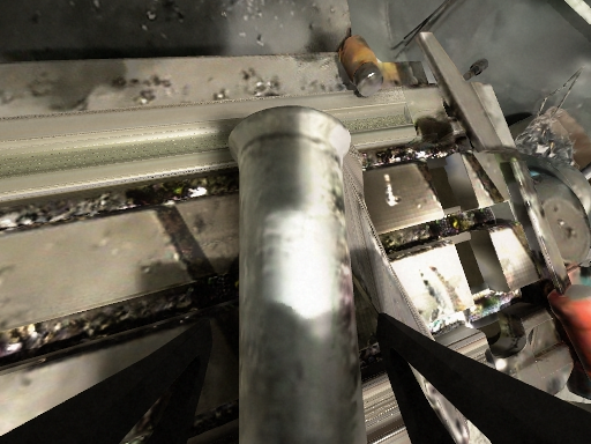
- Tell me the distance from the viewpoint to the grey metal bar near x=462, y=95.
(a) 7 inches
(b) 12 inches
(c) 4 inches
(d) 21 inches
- a
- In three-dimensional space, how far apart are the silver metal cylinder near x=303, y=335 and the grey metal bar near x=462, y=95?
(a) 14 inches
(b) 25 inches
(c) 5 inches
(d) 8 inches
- d
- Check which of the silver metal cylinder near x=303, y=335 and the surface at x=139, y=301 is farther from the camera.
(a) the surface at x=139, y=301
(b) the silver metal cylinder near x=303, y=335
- a
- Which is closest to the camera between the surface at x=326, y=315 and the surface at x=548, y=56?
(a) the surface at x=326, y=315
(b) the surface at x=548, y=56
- a
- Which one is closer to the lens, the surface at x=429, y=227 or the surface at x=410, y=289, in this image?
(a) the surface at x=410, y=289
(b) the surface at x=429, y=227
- a
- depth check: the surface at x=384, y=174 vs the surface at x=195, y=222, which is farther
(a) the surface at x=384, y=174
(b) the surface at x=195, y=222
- a
